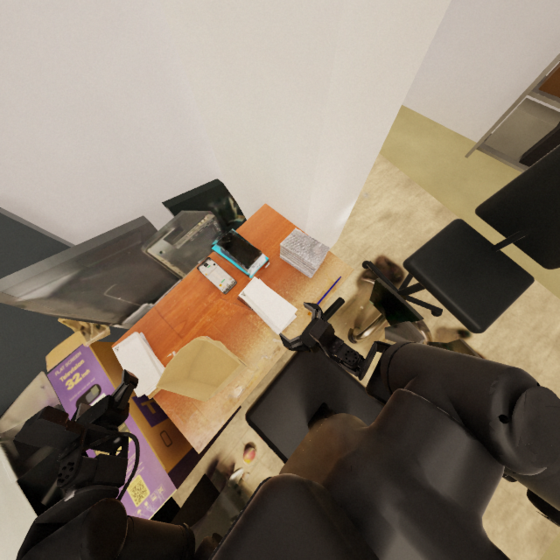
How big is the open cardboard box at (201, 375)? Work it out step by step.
Physical span ~ 16.2 cm
Endpoints: (175, 354), (220, 391)
Span in the image = sqrt((220 - 175)**2 + (391 - 354)**2) = 58 px
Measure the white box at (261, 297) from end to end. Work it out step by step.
Physical span ~ 18.3 cm
Endpoints: (246, 285), (289, 319)
Span in the image = sqrt((289 - 246)**2 + (319 - 285)**2) = 55 px
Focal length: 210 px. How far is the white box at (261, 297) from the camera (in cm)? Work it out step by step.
Distance from the camera = focal length * physical span / span in the image = 210 * 18.3 / 55 = 69.9 cm
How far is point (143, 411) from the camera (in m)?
0.662
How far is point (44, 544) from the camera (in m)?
0.301
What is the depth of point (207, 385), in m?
0.678
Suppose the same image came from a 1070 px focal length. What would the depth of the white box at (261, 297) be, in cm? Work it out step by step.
Distance from the camera = focal length * physical span / span in the image = 1070 * 18.3 / 55 = 356.0 cm
